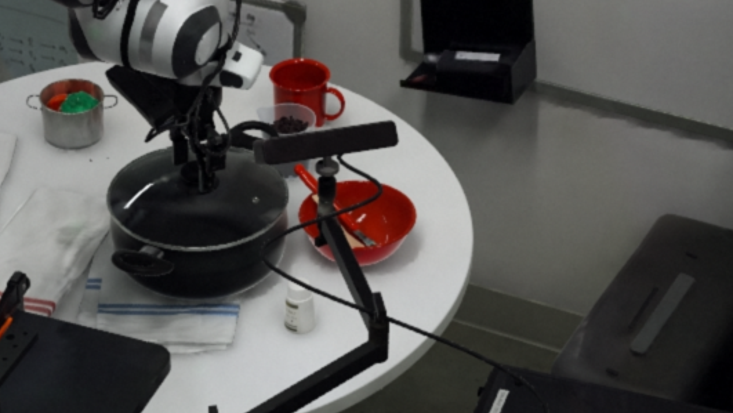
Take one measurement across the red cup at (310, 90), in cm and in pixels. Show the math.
Real size ≈ 12.5 cm
Edges: (270, 69), (344, 108)
Apparent size = √((344 − 270)² + (108 − 69)²) = 84 px
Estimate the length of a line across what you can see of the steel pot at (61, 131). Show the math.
Real size ≈ 11.2 cm
Edges: (61, 80), (94, 144)
Apparent size = √((94 − 61)² + (144 − 80)²) = 72 px
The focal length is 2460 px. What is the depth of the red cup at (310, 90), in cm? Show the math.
Depth = focal length × real size ÷ apparent size = 2460 × 12.5 ÷ 84 = 366.1 cm
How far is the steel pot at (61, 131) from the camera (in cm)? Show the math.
Depth = focal length × real size ÷ apparent size = 2460 × 11.2 ÷ 72 = 382.7 cm
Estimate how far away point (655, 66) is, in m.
3.938
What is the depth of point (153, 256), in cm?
321.4
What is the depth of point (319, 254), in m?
3.401
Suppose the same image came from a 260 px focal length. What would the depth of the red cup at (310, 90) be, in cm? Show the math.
Depth = focal length × real size ÷ apparent size = 260 × 12.5 ÷ 84 = 38.7 cm
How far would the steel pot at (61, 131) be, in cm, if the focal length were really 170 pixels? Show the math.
Depth = focal length × real size ÷ apparent size = 170 × 11.2 ÷ 72 = 26.4 cm
